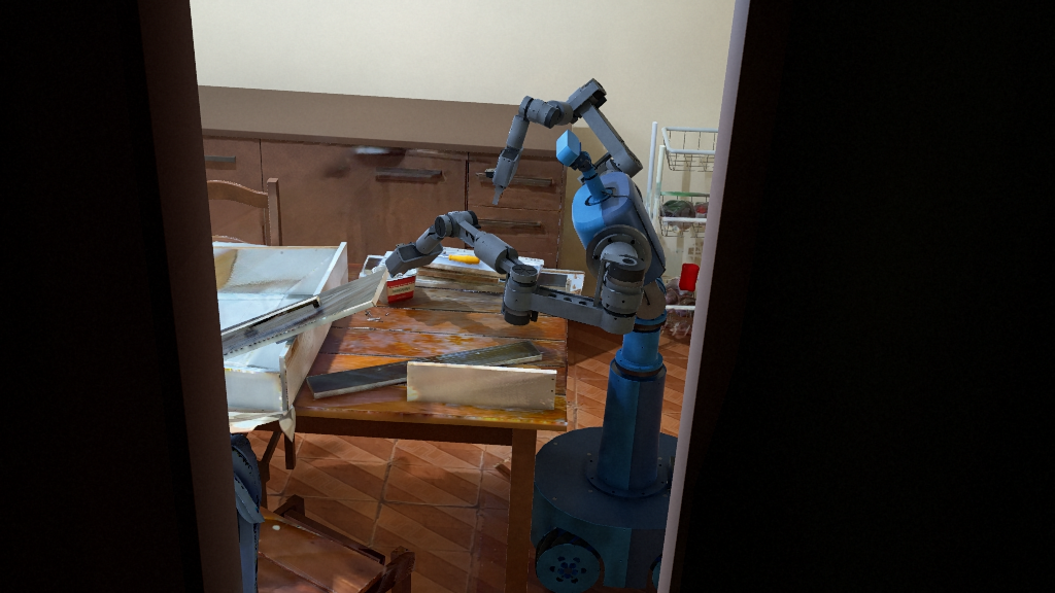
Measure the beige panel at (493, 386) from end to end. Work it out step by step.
Actual size ≈ 35.0 cm
Edge pixels: (407, 381), (555, 390)
Size in the image = √((555 − 407)² + (390 − 381)²) = 148 px
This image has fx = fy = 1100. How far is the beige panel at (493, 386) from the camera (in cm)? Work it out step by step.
Distance = focal length × actual size / size in the image = 1100 × 35.0 / 148 = 260.1 cm
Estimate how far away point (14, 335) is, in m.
1.199
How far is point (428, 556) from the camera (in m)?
3.331
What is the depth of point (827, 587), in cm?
160.3
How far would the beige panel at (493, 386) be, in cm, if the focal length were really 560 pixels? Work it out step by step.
Distance = focal length × actual size / size in the image = 560 × 35.0 / 148 = 132.4 cm
